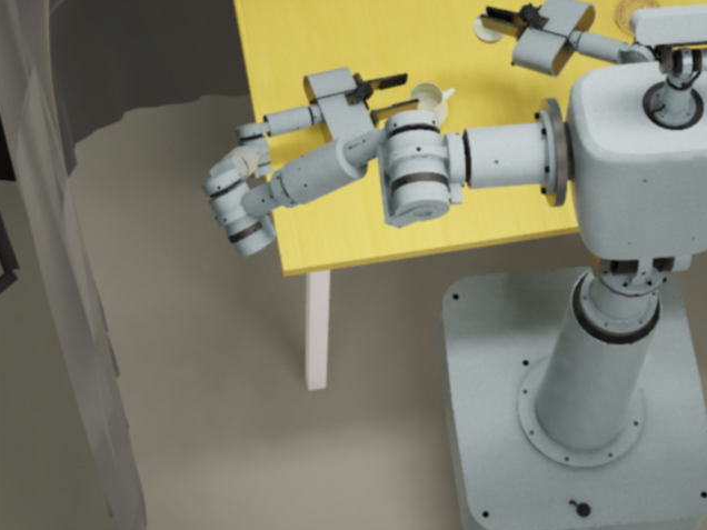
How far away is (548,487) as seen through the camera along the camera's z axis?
3896mm

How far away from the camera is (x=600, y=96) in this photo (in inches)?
117.13

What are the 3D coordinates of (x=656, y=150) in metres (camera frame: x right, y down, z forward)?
(0.445, -0.168, 2.926)

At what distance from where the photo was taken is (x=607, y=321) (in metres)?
3.46

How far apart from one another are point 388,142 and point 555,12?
653 millimetres

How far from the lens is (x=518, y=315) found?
4056 millimetres

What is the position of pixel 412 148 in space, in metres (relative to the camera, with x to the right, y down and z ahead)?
(0.089, -0.175, 2.984)

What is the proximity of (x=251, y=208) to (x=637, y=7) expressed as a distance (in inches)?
42.05

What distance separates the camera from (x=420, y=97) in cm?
379.9

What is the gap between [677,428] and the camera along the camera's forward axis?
3.96 meters

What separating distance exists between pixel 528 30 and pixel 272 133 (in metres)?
0.49

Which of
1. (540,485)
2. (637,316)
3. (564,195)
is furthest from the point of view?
(540,485)

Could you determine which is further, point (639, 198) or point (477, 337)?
point (477, 337)

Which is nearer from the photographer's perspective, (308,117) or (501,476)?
(308,117)

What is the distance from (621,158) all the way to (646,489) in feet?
3.79

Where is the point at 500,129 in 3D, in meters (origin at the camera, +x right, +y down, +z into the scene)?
(0.223, -0.205, 3.012)

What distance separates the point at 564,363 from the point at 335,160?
77.8 cm

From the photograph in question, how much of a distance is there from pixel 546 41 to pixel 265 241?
646 millimetres

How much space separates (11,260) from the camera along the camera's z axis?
2.28m

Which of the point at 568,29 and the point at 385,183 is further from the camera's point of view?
the point at 568,29

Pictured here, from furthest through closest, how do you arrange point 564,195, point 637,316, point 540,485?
point 540,485 → point 637,316 → point 564,195

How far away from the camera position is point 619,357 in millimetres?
3527

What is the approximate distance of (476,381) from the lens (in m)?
3.99
